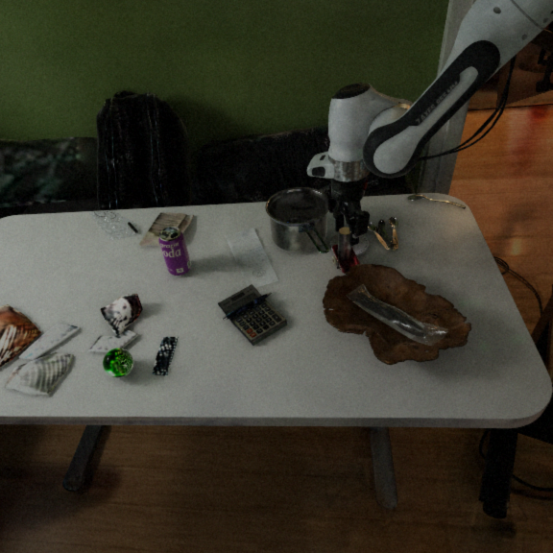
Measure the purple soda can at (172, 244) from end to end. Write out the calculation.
Actual size ≈ 12.7 cm
Endpoints: (168, 227), (181, 274)
Apparent size = √((181 − 168)² + (274 − 227)²) = 49 px
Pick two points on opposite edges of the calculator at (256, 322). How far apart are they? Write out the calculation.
Actual size ≈ 10.3 cm
Endpoints: (241, 332), (277, 310)
Apparent size = √((277 − 241)² + (332 − 310)²) = 42 px
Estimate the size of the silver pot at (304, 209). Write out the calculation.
Actual size ≈ 15.1 cm
Endpoints: (269, 221), (327, 220)
Apparent size = √((327 − 269)² + (221 − 220)²) = 58 px
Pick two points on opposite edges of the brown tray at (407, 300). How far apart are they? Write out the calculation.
Actual size ≈ 29.5 cm
Endpoints: (329, 280), (446, 349)
Apparent size = √((446 − 329)² + (349 − 280)²) = 136 px
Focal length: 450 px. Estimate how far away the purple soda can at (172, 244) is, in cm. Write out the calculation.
Distance from the camera = focal length × actual size / apparent size = 450 × 12.7 / 49 = 116.6 cm
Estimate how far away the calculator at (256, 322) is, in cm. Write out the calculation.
Distance from the camera = focal length × actual size / apparent size = 450 × 10.3 / 42 = 110.4 cm
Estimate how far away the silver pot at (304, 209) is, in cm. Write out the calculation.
Distance from the camera = focal length × actual size / apparent size = 450 × 15.1 / 58 = 117.2 cm
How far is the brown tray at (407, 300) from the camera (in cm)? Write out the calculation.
Distance from the camera = focal length × actual size / apparent size = 450 × 29.5 / 136 = 97.6 cm
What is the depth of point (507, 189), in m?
2.54
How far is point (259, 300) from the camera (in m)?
1.06
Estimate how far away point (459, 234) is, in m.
1.19
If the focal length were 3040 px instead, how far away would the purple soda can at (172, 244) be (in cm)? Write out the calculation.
Distance from the camera = focal length × actual size / apparent size = 3040 × 12.7 / 49 = 787.9 cm
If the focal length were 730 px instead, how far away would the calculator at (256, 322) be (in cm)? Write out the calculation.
Distance from the camera = focal length × actual size / apparent size = 730 × 10.3 / 42 = 179.0 cm
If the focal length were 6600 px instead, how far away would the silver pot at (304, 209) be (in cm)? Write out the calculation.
Distance from the camera = focal length × actual size / apparent size = 6600 × 15.1 / 58 = 1718.3 cm
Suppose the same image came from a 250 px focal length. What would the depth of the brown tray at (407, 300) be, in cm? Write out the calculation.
Distance from the camera = focal length × actual size / apparent size = 250 × 29.5 / 136 = 54.2 cm
